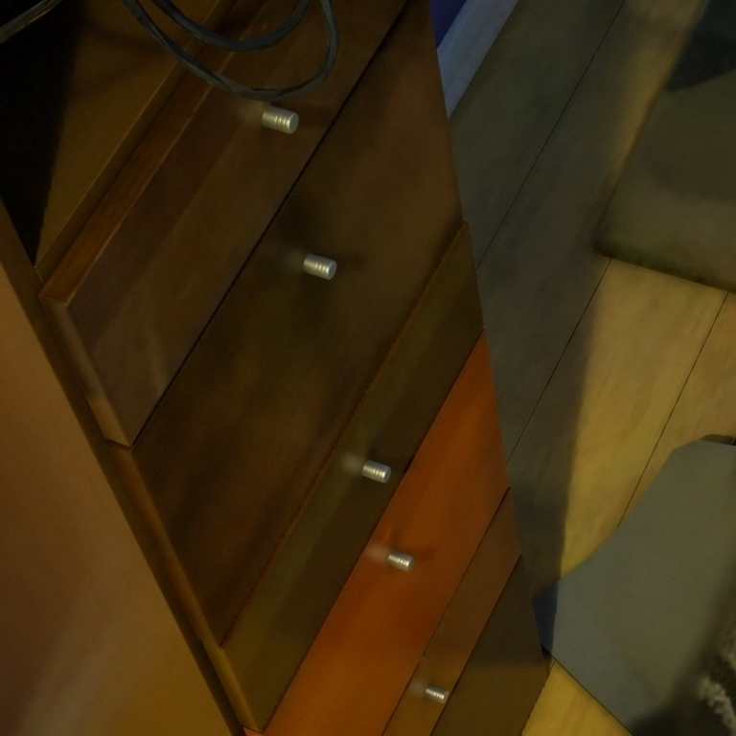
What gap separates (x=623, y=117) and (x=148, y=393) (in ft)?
4.699

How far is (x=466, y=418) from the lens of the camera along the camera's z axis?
1458 millimetres

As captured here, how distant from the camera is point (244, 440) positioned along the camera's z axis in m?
1.112

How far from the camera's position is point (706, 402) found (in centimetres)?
208.3

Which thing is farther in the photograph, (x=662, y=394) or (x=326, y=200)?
(x=662, y=394)

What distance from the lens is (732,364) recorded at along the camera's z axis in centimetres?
210.4

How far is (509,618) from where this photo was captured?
1.737m

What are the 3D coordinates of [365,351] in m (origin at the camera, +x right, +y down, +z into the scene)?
(-0.002, -0.011, 1.239)

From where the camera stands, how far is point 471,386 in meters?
1.447

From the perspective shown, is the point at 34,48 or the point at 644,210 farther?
the point at 644,210

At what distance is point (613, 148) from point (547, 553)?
542 mm

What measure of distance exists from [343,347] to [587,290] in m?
1.019

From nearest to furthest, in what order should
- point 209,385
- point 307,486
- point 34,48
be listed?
point 34,48
point 209,385
point 307,486

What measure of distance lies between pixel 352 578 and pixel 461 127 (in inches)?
43.53

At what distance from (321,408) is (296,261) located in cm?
13.3

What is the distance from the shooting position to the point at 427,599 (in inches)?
59.47

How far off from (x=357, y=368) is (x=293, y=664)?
0.679 feet

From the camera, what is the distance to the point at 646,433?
2.072m

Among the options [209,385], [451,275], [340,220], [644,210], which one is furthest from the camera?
[644,210]

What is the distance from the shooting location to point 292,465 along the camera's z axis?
1.188m

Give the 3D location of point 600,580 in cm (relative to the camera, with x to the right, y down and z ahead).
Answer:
(23.4, 21.4, 197.1)

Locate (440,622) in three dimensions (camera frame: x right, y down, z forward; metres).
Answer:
(0.058, 0.203, 1.560)

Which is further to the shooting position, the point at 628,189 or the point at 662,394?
the point at 628,189
